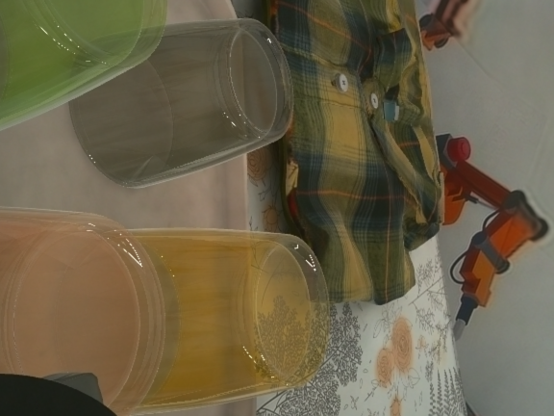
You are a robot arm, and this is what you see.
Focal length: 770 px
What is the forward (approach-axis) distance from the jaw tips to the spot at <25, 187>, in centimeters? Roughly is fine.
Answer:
around 16 cm
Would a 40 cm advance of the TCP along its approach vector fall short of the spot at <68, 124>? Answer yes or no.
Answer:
no
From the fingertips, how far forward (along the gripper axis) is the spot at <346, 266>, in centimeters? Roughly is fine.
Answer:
around 28 cm
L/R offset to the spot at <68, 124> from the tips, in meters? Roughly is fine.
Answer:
0.12 m to the left
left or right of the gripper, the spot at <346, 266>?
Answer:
right
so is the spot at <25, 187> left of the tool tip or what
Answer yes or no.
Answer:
yes
